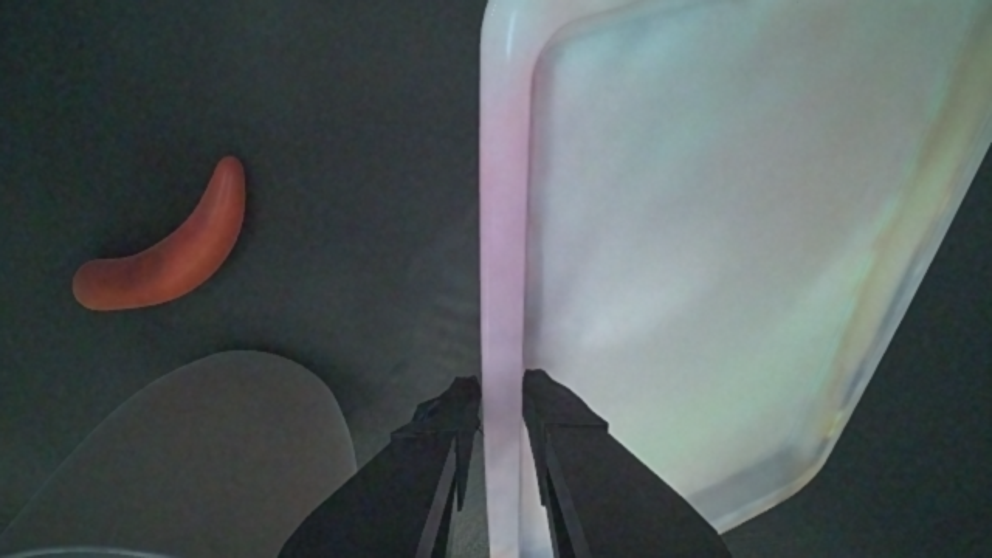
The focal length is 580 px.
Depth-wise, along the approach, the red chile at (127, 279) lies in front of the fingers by 77 mm.
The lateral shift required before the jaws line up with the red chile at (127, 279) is 144 mm left.
